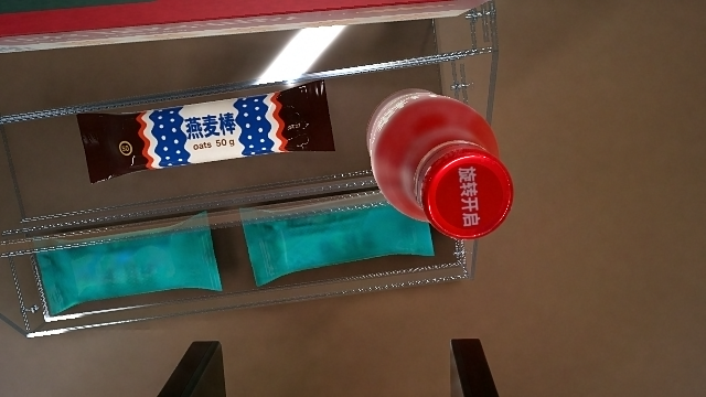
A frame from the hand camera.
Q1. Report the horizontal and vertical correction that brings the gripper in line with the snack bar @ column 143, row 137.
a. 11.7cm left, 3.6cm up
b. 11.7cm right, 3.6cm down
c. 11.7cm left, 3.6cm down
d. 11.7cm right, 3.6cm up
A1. a.

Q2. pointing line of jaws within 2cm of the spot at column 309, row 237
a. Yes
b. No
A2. b.

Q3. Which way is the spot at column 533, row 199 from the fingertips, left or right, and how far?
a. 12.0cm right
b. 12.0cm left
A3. a.

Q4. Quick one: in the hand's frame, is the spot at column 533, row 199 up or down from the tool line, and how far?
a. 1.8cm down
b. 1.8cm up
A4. a.

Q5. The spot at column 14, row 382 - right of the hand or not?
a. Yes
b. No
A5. b.

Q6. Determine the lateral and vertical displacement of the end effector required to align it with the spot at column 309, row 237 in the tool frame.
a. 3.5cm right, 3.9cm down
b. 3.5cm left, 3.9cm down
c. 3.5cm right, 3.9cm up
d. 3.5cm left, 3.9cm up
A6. b.

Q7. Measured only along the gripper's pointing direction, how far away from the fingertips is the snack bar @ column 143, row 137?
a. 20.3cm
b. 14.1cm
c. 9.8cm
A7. a.

